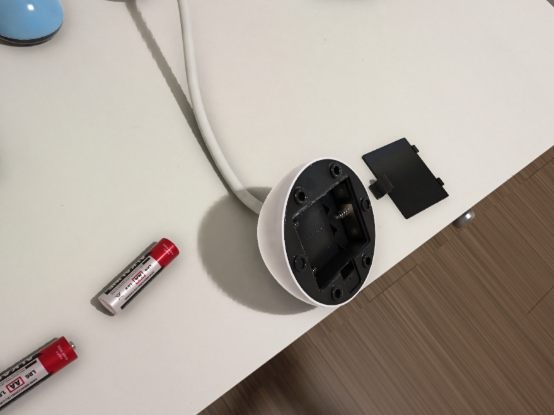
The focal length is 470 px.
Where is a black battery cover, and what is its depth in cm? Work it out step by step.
Position in the image: (416, 180)
Edges: (384, 146), (420, 212)
Size in the image = √((420 − 384)² + (212 − 146)²) = 75 px
Physical size ≈ 6.1 cm
Depth = focal length × physical size ÷ size in the image = 470 × 6.1 ÷ 75 = 38.2 cm
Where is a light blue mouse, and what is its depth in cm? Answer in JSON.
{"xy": [10, 7], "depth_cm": 30.6}
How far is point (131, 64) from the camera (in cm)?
34.6
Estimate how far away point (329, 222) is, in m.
0.297
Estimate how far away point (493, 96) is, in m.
0.449
